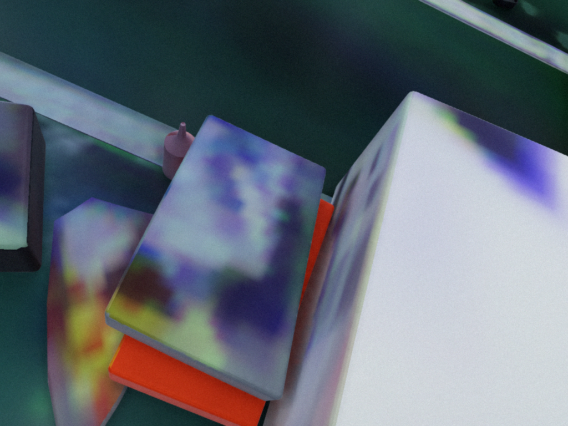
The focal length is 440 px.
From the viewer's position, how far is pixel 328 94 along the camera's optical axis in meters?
0.521

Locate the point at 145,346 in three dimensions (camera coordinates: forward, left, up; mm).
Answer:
(292, 92, -89)

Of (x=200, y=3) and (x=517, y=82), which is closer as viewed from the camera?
(x=200, y=3)

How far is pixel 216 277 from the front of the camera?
294 millimetres

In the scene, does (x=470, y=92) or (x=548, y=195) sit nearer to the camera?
(x=548, y=195)

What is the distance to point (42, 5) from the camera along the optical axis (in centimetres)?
46.3

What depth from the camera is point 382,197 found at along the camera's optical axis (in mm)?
283

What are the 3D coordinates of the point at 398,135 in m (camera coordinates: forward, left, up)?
(0.308, -0.080, 0.055)

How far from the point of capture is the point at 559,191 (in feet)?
1.057

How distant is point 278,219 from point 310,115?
0.686 feet

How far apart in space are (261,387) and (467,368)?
0.122 meters

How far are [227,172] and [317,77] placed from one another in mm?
251

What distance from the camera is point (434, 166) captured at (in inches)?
11.80

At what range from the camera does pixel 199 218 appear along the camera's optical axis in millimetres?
308

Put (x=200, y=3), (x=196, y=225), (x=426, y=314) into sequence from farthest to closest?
1. (x=200, y=3)
2. (x=196, y=225)
3. (x=426, y=314)

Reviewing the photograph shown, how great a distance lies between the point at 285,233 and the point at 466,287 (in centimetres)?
12.8

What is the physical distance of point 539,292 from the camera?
0.912ft
